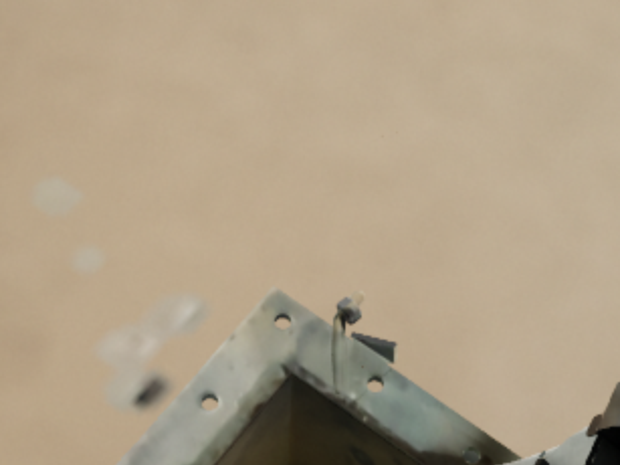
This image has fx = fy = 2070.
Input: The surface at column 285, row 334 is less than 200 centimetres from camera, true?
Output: yes
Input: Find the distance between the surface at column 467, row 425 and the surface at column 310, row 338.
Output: Around 12 centimetres, point to point.
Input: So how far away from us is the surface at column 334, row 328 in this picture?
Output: The camera is 137 centimetres from the surface at column 334, row 328.
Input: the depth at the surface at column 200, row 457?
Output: About 132 centimetres from the camera.
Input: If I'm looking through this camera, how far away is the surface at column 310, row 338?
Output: 137 centimetres.
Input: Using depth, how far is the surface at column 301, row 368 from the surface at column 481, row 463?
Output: It's about 13 centimetres.
